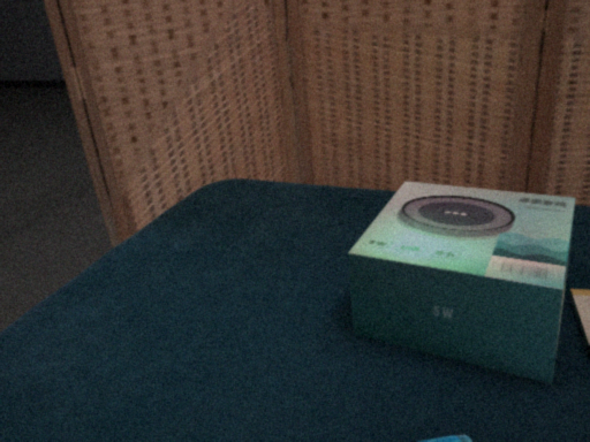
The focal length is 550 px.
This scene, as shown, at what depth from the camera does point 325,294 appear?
54.7 cm

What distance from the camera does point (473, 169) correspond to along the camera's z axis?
1.01 metres

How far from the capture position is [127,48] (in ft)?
2.65

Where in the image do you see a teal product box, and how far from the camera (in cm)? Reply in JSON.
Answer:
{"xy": [433, 239], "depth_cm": 46.4}

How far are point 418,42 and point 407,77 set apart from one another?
0.207 ft

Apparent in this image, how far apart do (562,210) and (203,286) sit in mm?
360

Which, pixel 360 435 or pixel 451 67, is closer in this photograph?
pixel 360 435

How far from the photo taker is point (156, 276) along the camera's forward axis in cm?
60.7

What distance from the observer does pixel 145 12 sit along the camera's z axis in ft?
2.66

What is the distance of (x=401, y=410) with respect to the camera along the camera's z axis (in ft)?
1.32

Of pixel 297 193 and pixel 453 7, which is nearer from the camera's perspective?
pixel 297 193

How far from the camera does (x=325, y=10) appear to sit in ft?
3.14

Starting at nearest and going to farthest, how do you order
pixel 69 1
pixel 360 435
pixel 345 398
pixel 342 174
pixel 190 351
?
pixel 360 435 → pixel 345 398 → pixel 190 351 → pixel 69 1 → pixel 342 174

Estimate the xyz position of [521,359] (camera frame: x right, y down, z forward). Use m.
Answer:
(0.173, 0.106, 0.418)

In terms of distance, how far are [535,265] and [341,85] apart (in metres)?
0.66

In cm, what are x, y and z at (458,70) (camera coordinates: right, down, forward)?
(28.2, -26.0, 94.4)

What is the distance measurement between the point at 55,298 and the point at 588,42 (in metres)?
0.86

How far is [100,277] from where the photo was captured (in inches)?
24.23
